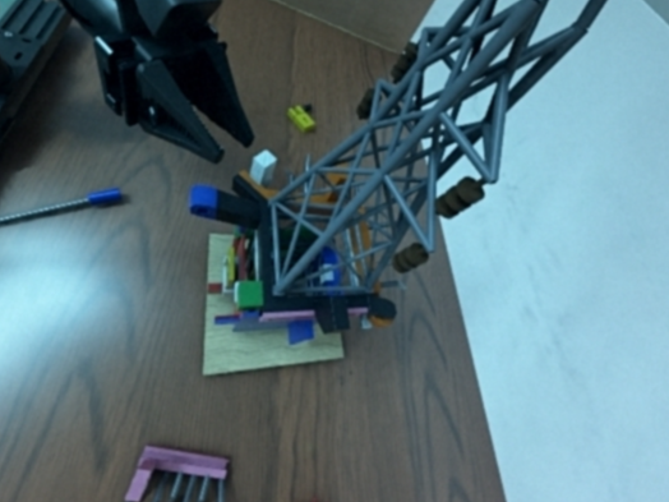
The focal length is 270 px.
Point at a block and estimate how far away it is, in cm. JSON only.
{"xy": [262, 175], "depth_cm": 24.1}
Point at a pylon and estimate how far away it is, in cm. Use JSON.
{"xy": [416, 254], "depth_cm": 12.8}
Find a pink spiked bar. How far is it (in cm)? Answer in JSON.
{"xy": [204, 466], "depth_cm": 29.8}
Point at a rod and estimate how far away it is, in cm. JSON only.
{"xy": [97, 198], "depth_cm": 37.1}
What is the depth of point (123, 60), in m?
0.201
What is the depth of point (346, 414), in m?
0.383
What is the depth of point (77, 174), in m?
0.389
